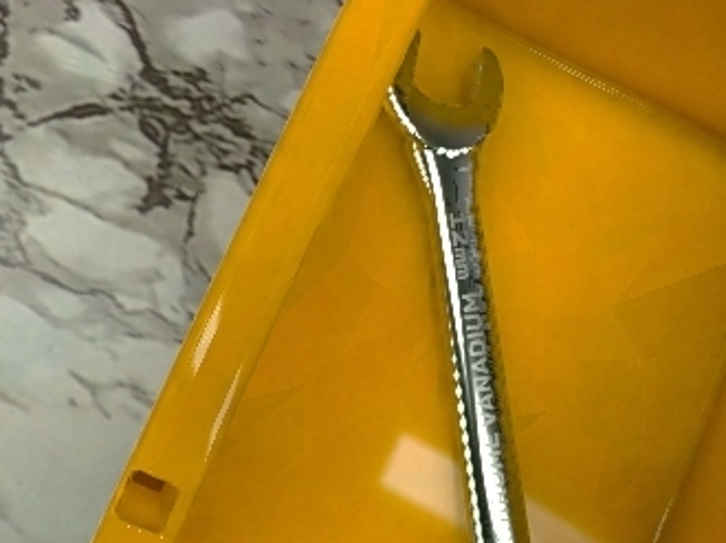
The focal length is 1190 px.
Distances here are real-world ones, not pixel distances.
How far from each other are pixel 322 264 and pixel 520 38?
65 mm

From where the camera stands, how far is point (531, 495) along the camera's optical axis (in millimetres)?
243

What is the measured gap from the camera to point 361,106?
0.16 meters

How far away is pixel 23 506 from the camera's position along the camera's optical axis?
0.23 meters

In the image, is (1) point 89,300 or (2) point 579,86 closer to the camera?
(1) point 89,300

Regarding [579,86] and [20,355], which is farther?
[579,86]

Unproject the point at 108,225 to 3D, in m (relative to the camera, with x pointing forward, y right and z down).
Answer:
(0.237, -0.051, -0.009)

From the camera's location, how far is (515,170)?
25.1 cm

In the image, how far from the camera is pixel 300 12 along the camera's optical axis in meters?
0.25

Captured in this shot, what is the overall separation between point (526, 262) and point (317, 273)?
44 mm

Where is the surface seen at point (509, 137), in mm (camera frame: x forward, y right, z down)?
(251, 31, -28)

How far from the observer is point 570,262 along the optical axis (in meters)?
0.25

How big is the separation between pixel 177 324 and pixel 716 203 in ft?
0.39

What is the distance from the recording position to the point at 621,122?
257 millimetres

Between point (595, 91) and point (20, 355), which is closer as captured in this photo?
point (20, 355)

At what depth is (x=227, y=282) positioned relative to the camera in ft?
0.52

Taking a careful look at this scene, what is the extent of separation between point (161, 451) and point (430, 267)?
103 mm

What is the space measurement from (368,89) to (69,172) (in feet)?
0.31

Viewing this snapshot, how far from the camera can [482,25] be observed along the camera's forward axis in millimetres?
253

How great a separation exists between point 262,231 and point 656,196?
0.408ft

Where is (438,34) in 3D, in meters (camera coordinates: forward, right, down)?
(0.251, 0.016, -0.050)
